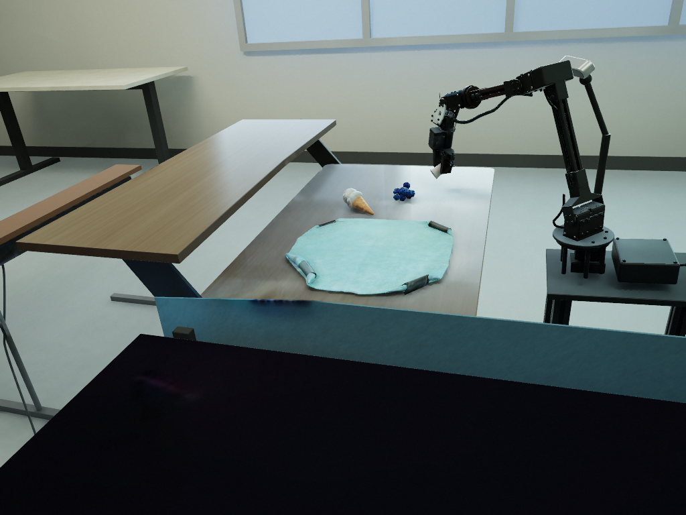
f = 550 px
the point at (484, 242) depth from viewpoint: 1061 mm.
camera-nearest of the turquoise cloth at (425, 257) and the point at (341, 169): The turquoise cloth at (425, 257).
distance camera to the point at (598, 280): 1011 mm.
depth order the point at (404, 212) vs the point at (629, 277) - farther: The point at (404, 212).
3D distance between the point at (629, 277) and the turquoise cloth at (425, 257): 354 mm.
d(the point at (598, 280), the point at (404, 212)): 421 mm.
